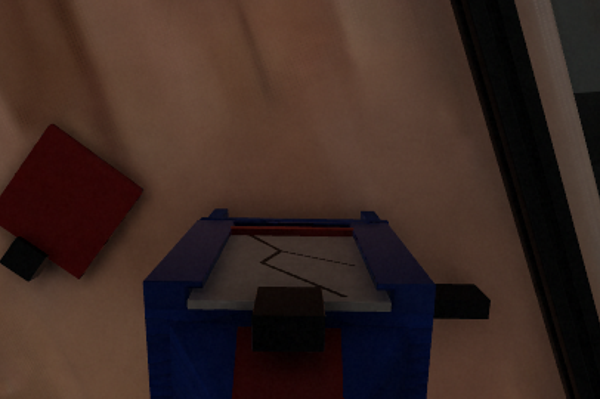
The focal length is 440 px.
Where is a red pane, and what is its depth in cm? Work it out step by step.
Pixel: (62, 189)
Edge pixels: (14, 271), (97, 156)
Size in the image = √((97 - 14)² + (271 - 156)²) = 142 px
Actual size ≈ 7.5 cm
Depth = focal length × actual size / size in the image = 440 × 7.5 / 142 = 23.2 cm
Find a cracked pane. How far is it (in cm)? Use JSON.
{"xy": [285, 309], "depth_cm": 10.9}
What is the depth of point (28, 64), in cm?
22.0
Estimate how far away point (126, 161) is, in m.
0.229
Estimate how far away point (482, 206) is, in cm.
23.3
